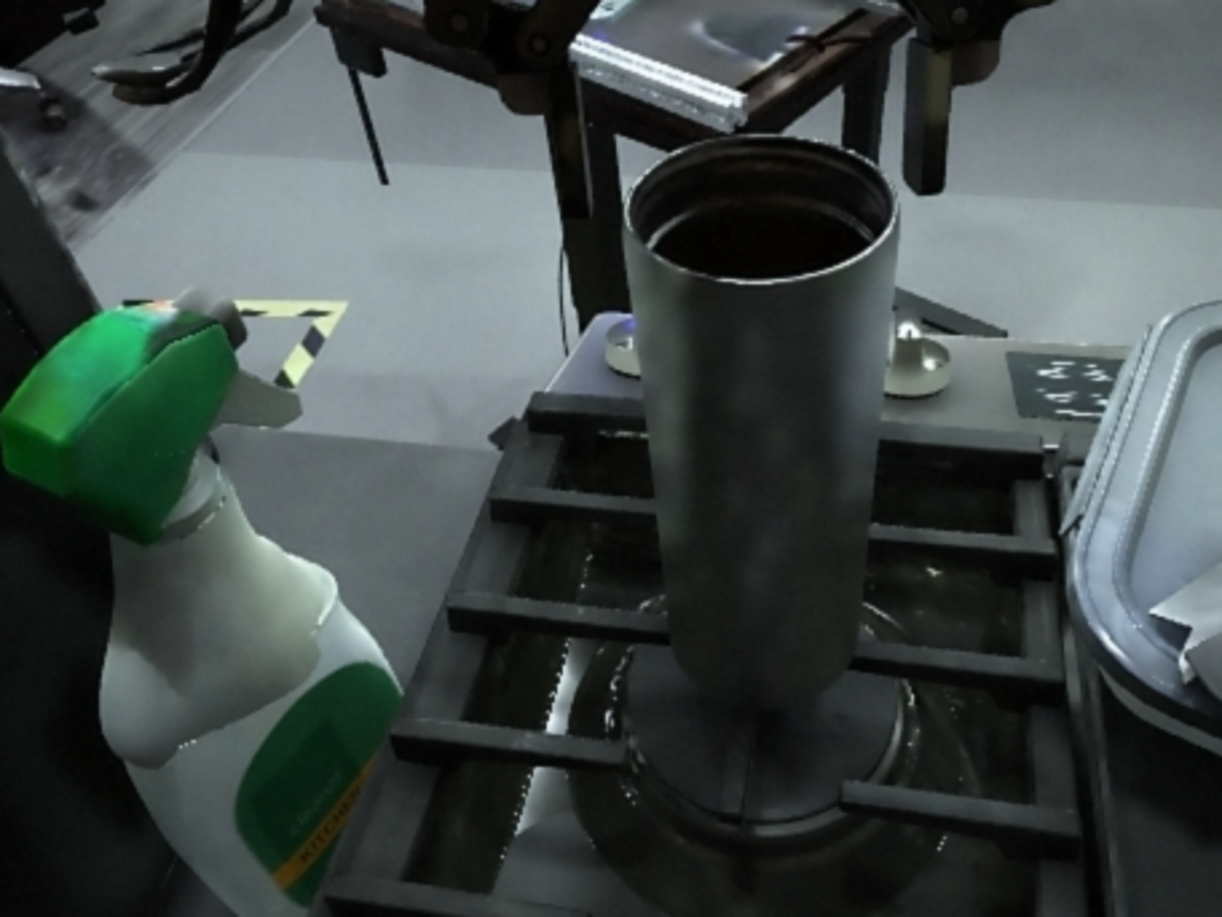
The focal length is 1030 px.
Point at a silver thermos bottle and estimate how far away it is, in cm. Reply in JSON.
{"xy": [749, 462], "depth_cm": 28.9}
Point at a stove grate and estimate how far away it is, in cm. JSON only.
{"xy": [355, 883], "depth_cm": 33.9}
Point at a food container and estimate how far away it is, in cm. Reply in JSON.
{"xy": [1217, 609], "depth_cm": 33.5}
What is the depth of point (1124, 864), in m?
0.345
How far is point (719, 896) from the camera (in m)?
0.392
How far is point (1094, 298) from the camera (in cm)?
206.7
